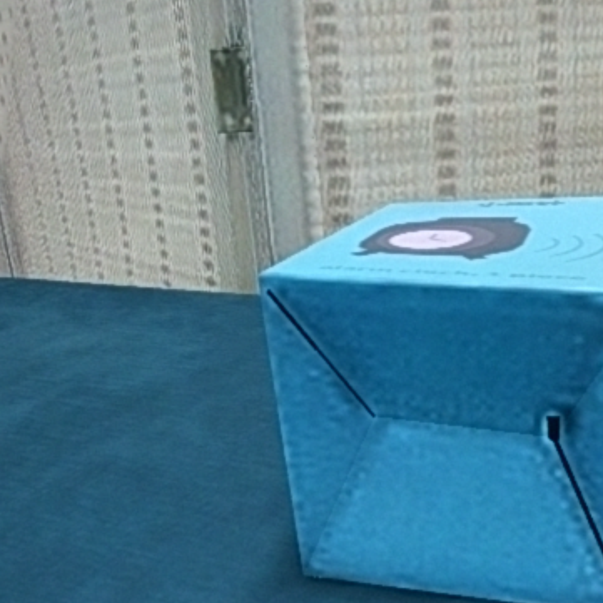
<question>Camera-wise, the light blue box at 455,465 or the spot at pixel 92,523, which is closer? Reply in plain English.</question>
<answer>The light blue box at 455,465 is in front.</answer>
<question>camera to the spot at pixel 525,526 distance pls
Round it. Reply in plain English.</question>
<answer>Estimated at 0.16 m.</answer>
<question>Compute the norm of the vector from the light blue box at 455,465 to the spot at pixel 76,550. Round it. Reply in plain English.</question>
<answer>Roughly 0.10 m.</answer>
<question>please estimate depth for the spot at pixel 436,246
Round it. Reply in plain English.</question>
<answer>I'd estimate 0.17 m.</answer>
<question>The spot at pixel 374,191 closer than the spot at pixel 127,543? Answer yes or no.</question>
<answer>no</answer>
